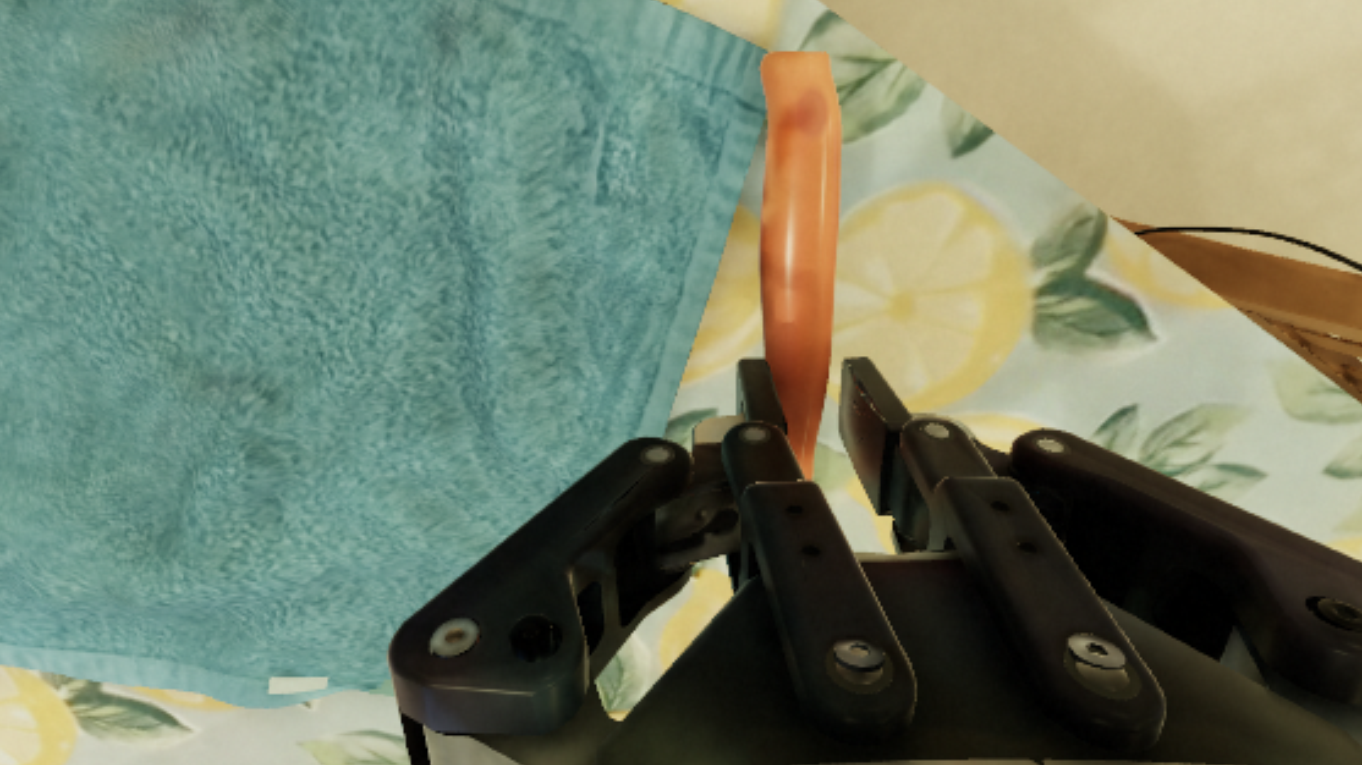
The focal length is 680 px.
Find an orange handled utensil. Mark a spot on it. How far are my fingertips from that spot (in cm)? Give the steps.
Where the fingertips would meet: pixel (801, 393), depth ≈ 17.3 cm
Orange handled utensil: pixel (798, 230), depth ≈ 15.0 cm
Forward = object depth - fingertip depth = 15.0 - 17.3 = -2.3 cm
Right of the fingertips ≈ -0.4 cm
Down from the fingertips ≈ -3.7 cm
Total distance = √(forward² + right² + down²) = √((-2.3)² + (-0.4)² + (-3.7)²) = 4.4 cm
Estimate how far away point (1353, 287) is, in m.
0.413
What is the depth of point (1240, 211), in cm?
99.0
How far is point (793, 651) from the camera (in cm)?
7.6
